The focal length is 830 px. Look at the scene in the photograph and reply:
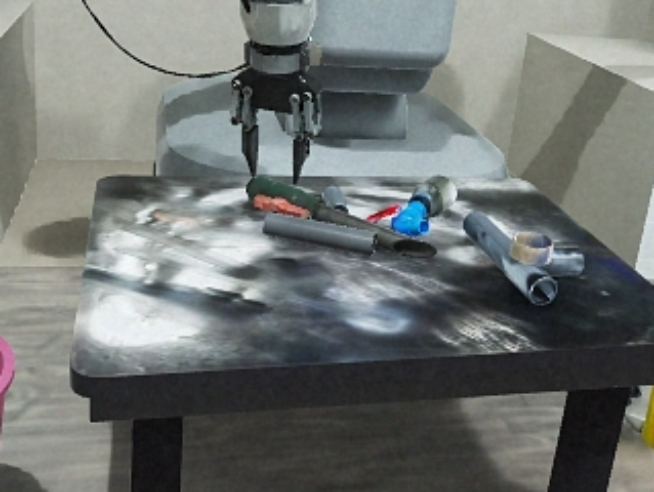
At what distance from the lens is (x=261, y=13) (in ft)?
2.577

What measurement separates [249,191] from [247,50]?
21.0cm

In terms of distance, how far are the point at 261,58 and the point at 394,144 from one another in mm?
507

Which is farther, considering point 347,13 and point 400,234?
point 347,13

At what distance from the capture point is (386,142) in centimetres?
130.3

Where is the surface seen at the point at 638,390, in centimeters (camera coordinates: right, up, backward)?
(44.8, -20.6, -120.7)

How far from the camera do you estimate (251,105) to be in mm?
874

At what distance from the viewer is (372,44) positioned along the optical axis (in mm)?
1097

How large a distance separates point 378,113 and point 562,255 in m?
0.491

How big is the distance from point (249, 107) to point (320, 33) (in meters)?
0.263

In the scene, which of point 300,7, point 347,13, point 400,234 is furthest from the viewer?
point 347,13

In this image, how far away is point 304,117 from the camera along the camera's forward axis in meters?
0.883

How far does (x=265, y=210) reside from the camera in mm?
973

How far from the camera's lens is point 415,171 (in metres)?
1.247

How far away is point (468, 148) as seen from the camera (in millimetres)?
1335

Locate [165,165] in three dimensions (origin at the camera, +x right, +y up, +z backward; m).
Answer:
(-0.244, 0.123, -1.264)
